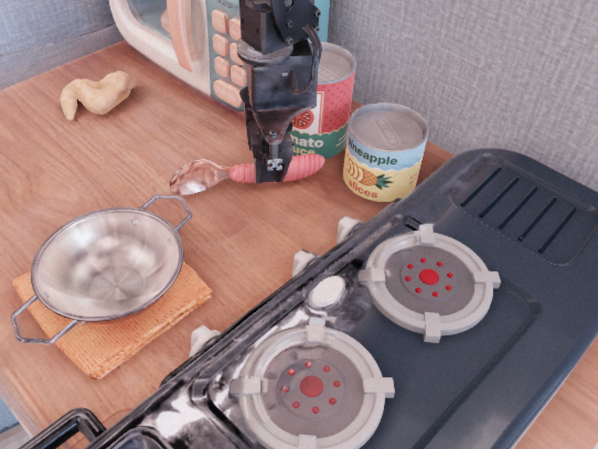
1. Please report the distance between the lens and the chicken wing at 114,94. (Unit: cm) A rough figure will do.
Roughly 57 cm.
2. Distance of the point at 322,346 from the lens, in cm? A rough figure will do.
Roughly 35 cm.
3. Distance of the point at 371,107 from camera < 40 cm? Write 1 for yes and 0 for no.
0
